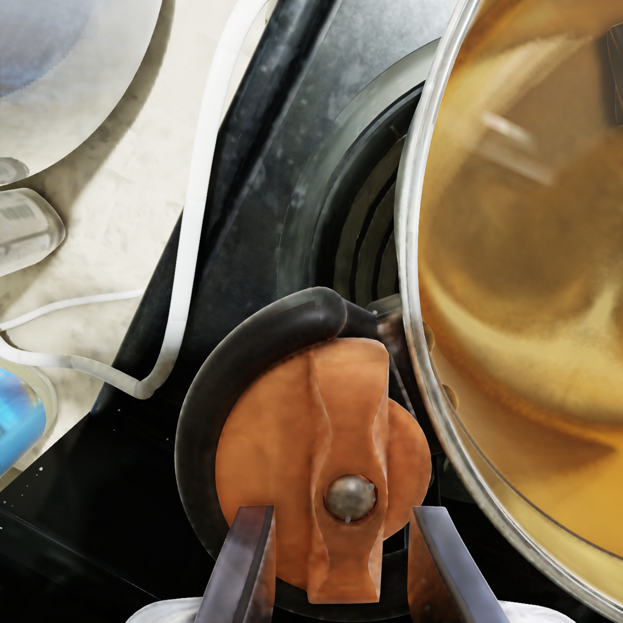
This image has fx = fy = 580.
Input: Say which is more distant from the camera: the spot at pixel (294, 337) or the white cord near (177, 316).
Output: white cord near (177, 316)
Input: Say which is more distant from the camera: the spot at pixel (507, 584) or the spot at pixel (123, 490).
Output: spot at pixel (507, 584)
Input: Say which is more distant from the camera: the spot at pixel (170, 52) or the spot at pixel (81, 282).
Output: spot at pixel (81, 282)
